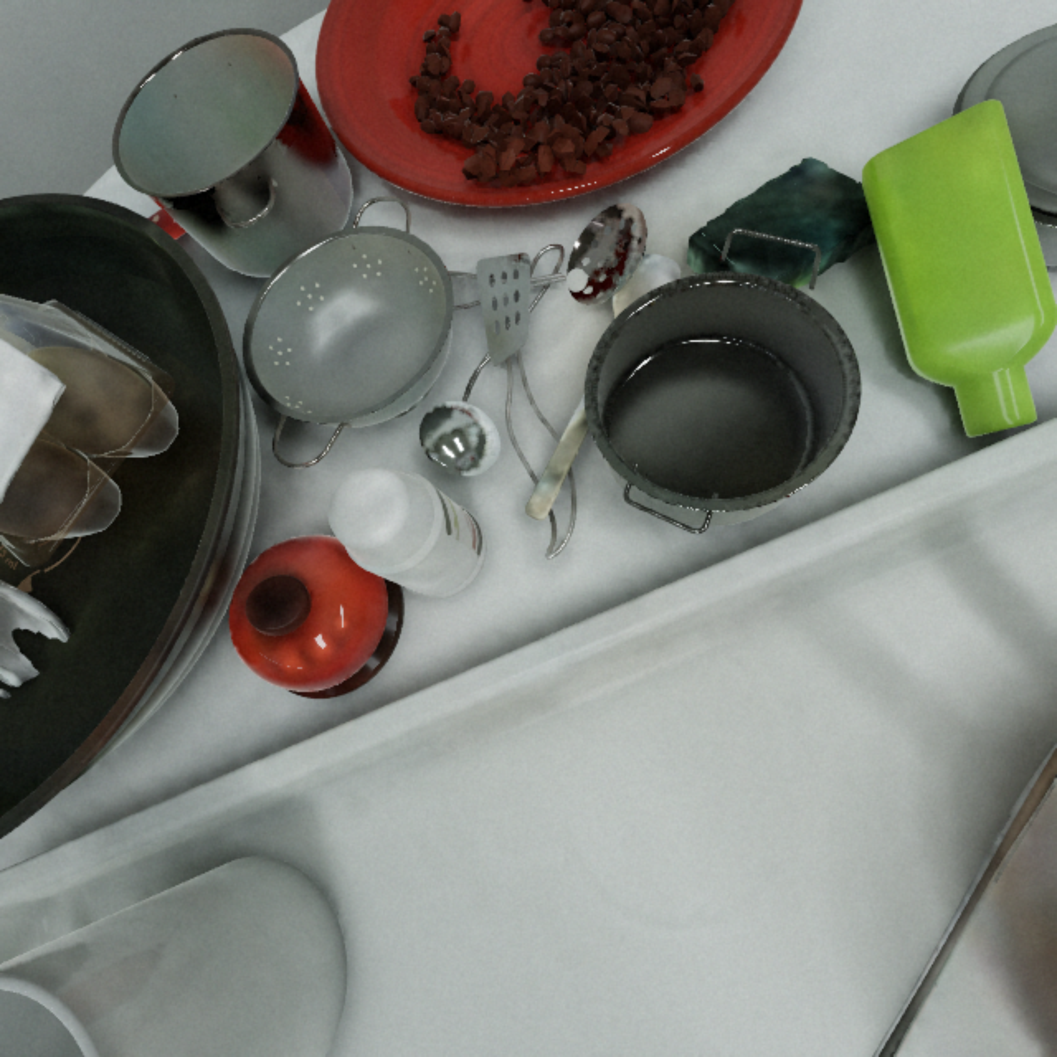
From the image, the width of the gray perforated bowl located at (379, 308) is estimated at 9.7 cm.
The true width of the small white shaker located at (375, 501) is 3.6 cm.
Side to side, the width of the pot located at (732, 370) is about 9.5 cm.
Between the pot located at (732, 370) and the steel cup located at (225, 129), the one more in the foreground is the pot.
Of the two, the small white shaker located at (375, 501) and the gray perforated bowl located at (379, 308), the farther is the gray perforated bowl.
